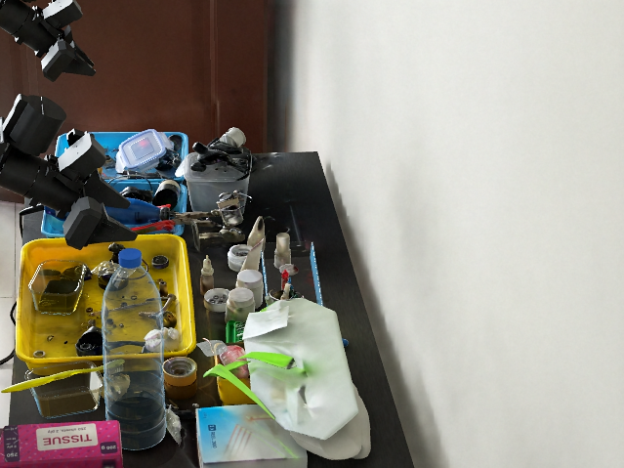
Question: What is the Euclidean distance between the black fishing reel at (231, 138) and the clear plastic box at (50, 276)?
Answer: 0.45 metres

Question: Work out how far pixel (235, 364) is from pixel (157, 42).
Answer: 1.31 metres

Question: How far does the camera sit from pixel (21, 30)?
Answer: 2.65 metres

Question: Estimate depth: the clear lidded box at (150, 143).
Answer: 3.03 metres

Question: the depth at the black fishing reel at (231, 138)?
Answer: 2.90 metres

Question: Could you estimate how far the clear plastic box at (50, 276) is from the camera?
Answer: 2.67 metres

